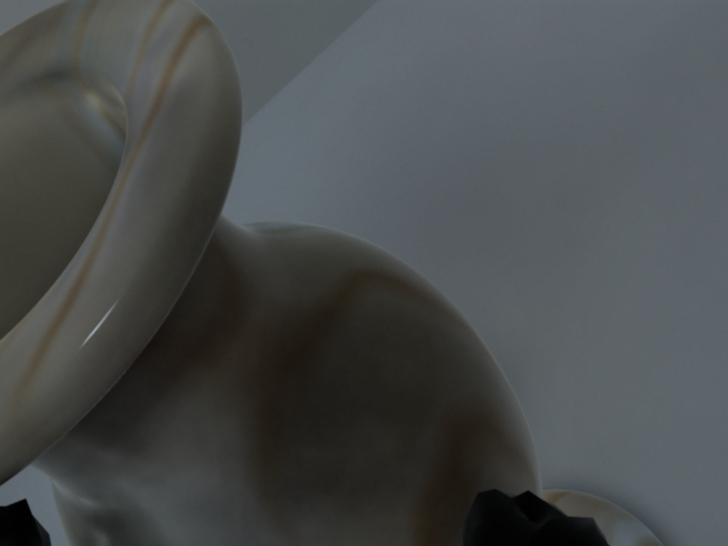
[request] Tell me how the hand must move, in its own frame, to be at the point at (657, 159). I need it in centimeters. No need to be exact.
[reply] right 11, down 3 and forward 23
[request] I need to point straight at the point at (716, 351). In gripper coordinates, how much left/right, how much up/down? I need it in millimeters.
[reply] right 113 and down 66
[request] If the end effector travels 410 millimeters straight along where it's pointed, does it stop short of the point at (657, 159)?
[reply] No.
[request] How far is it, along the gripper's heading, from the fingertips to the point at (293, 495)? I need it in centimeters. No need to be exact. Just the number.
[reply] 2
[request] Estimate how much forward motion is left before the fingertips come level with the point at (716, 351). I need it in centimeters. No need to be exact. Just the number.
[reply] 16
